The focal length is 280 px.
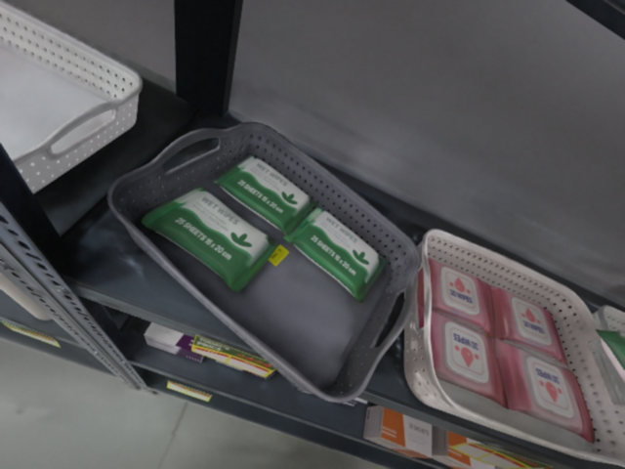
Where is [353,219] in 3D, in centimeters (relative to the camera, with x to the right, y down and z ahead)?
(6.5, -2.4, 45.1)

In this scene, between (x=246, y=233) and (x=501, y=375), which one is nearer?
(x=246, y=233)

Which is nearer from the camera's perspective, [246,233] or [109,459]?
[246,233]

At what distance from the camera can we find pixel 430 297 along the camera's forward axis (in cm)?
35.0

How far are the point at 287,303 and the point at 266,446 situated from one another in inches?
35.39

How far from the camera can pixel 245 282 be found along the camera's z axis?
34.6 centimetres

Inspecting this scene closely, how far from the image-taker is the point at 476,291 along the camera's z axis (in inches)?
18.11

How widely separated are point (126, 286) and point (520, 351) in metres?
0.550

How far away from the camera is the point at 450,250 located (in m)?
0.483

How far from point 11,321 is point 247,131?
2.083ft

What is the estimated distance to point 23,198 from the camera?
0.793ft

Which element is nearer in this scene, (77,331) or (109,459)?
(77,331)

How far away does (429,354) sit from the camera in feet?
1.055

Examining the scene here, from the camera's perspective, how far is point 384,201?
1.828 feet

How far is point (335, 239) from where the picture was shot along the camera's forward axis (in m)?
0.419

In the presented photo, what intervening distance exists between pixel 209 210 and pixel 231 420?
0.925 m

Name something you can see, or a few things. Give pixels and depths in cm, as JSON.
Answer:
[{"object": "pink wipe packet", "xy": [553, 405], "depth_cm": 38.9}, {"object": "green wipe packet", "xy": [218, 247], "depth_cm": 34.4}]

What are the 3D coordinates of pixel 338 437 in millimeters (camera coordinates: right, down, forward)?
(92, 721, 1002)
